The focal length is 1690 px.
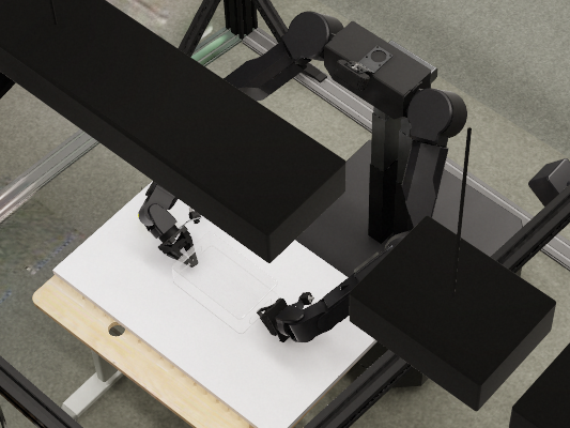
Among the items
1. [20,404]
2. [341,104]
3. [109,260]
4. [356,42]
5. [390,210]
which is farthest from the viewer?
[341,104]

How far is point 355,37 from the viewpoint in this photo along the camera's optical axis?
14.045 feet

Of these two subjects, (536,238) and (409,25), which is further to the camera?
(409,25)

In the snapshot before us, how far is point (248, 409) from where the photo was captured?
4.278m

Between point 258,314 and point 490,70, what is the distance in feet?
5.584

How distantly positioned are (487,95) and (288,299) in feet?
4.907

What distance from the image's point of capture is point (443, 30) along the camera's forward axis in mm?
5829

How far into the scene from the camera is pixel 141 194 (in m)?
4.683

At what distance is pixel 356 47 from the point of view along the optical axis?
4.262m

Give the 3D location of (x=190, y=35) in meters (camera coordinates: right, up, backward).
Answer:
(-0.317, 0.599, -5.686)

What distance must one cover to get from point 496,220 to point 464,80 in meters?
0.791

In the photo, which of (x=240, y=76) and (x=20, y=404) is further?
(x=240, y=76)

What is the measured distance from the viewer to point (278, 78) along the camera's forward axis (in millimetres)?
4389

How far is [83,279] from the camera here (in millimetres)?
4522

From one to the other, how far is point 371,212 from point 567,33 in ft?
4.224

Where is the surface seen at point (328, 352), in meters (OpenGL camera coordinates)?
(0.113, -0.358, -4.370)

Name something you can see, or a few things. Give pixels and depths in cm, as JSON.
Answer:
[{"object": "clear plastic bin", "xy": [204, 275], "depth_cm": 441.3}]

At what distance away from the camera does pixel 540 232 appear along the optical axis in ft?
9.571
